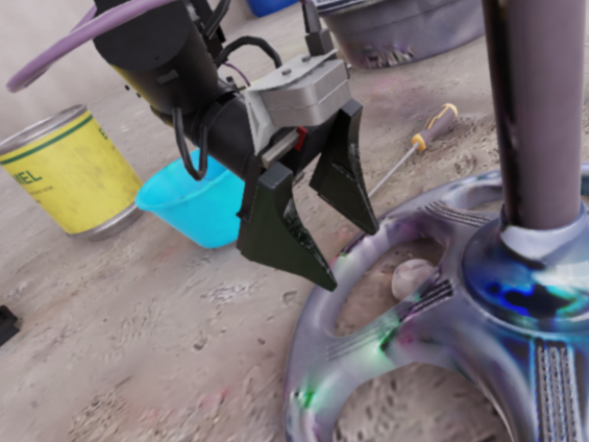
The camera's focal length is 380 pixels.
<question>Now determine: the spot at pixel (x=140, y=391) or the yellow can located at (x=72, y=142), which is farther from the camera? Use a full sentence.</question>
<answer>Looking at the spot at pixel (x=140, y=391) and the yellow can located at (x=72, y=142), the one further back is the yellow can located at (x=72, y=142).</answer>
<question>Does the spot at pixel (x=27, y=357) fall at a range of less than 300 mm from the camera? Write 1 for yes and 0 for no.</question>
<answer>0</answer>
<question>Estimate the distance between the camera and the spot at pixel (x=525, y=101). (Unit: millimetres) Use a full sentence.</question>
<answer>From the lens, the spot at pixel (x=525, y=101) is about 154 mm away.</answer>
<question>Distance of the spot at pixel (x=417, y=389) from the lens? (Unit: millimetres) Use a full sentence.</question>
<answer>Measured from the camera, the spot at pixel (x=417, y=389) is 283 mm away.</answer>
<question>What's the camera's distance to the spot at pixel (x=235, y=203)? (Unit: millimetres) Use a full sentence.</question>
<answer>From the lens, the spot at pixel (x=235, y=203) is about 525 mm away.</answer>
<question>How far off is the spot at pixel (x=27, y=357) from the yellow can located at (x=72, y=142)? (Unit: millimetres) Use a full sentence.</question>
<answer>The estimated distance from the spot at pixel (x=27, y=357) to the yellow can located at (x=72, y=142) is 336 mm.</answer>
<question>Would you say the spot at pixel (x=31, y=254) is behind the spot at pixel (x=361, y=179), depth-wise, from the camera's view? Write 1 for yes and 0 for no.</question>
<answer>1</answer>
